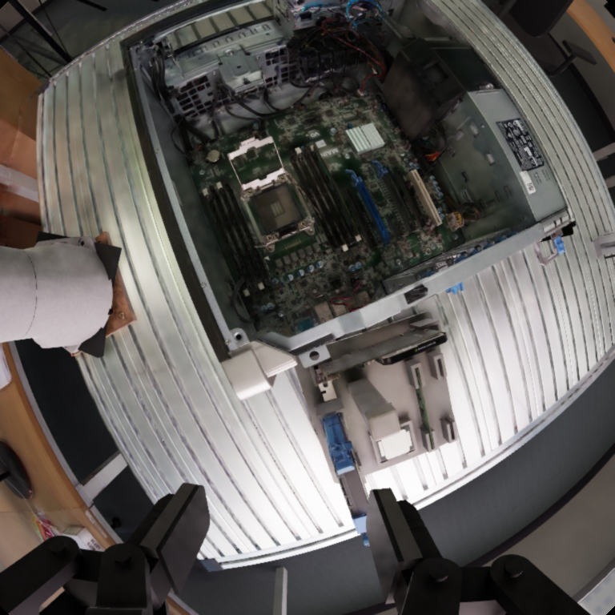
**How far is the green ram stick at x=426, y=426 from the end effector fingertips? Answer in a sentence.**
From the fingertips, the distance to the green ram stick at x=426, y=426 comes to 366 mm.

**how do i move the hand so it points straight at the gpu at x=387, y=355, left/right and up/down
Answer in a sentence.**
Before approaching the gpu at x=387, y=355, the arm must first move 98 mm right and 12 mm up.

**how do i move the hand so it points straight at point x=66, y=297, left/right and up/down
Answer in a sentence.**
Before approaching point x=66, y=297, the arm must first move 292 mm left and 80 mm up.

